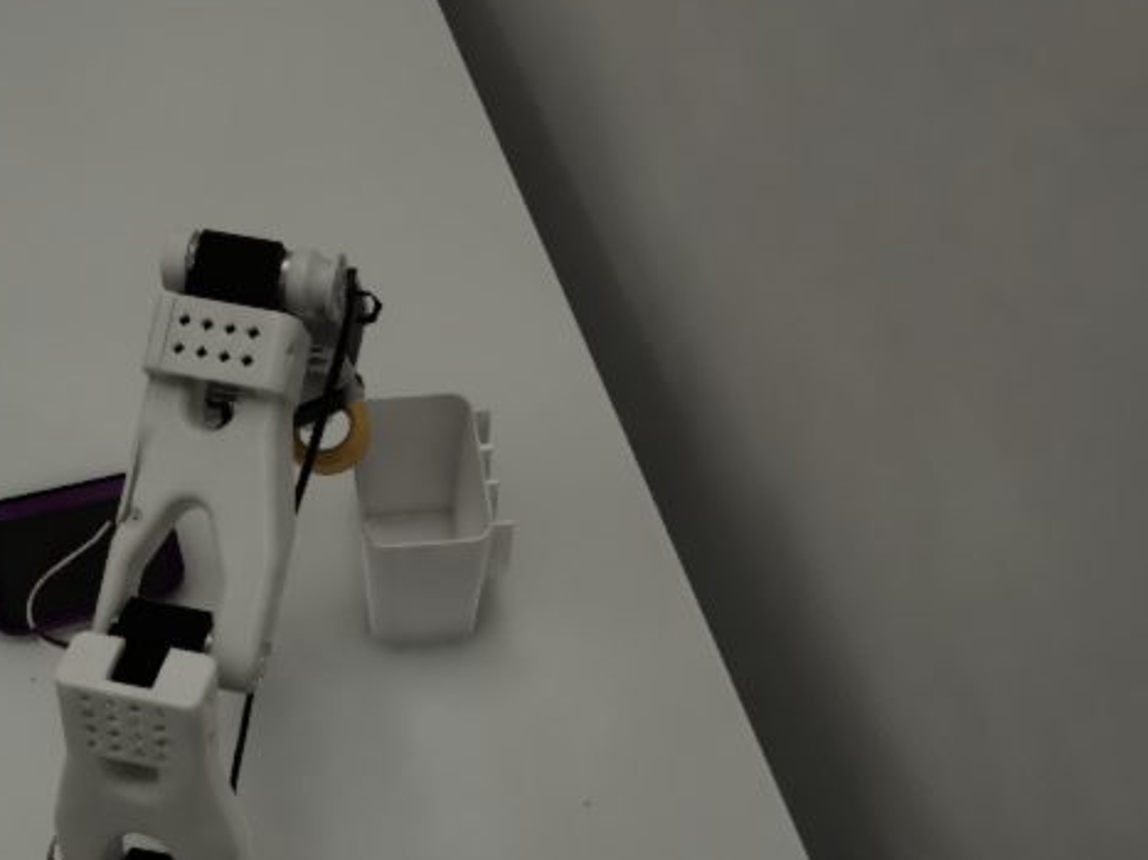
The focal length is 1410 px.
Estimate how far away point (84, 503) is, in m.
0.797
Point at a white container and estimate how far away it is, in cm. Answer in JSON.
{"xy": [439, 498], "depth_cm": 79.1}
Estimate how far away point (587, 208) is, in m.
1.023
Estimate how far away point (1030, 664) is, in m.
0.595
